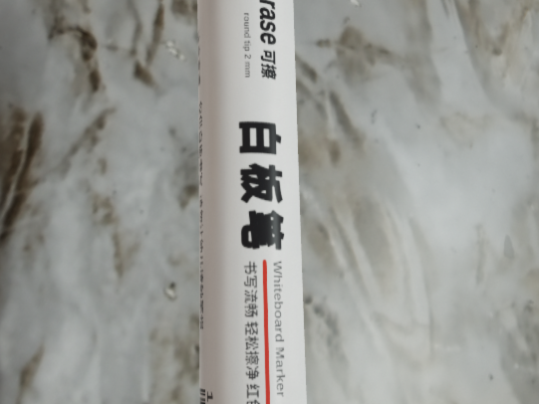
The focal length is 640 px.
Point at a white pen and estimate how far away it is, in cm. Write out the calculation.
Location: (236, 369)
Edge pixels: (199, 239), (300, 238)
Apparent span = √((300 − 199)² + (239 − 238)²) = 101 px
Physical span ≈ 1.5 cm
Distance = focal length × physical span / apparent span = 640 × 1.5 / 101 = 9.5 cm
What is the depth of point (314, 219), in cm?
17.8
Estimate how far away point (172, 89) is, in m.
0.17
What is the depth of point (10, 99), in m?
0.16
